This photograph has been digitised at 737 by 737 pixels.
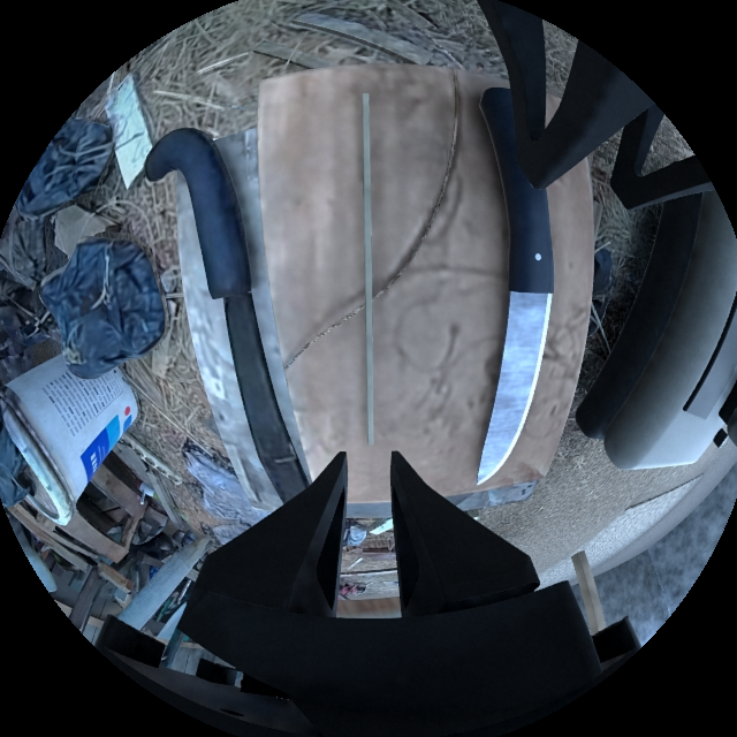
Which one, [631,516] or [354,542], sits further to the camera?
[631,516]

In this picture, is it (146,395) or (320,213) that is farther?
(146,395)

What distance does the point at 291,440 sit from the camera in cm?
20.5

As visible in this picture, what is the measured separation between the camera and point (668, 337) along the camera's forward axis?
190mm

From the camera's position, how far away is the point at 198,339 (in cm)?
17.2

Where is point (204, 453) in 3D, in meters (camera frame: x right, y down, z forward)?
(-0.407, 0.210, 0.559)

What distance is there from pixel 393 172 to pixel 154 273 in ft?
1.43

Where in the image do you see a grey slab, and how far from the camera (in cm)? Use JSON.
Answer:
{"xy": [255, 476], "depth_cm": 22.3}

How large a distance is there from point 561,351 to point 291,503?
0.17 m

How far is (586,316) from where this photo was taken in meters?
0.13

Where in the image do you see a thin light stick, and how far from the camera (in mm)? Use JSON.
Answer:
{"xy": [366, 261], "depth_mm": 121}

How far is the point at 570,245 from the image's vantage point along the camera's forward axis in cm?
11.4

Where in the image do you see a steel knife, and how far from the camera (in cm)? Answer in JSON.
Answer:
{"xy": [530, 278], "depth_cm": 10.9}

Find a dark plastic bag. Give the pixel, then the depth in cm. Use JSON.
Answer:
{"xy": [116, 281], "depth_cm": 24.6}

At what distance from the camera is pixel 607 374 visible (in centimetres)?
29.6

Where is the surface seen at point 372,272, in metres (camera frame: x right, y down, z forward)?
(0.002, -0.047, 0.125)

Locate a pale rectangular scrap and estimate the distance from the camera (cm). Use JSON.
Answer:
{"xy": [136, 171], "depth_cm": 22.6}

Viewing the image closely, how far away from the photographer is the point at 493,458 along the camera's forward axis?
0.16 m

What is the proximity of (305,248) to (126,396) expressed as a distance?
25.23 inches

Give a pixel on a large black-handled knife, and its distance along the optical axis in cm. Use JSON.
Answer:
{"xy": [228, 235], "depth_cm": 12.6}

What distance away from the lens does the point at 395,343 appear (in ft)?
0.46

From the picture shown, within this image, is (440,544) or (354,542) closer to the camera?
(440,544)

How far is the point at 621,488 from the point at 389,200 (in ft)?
4.01
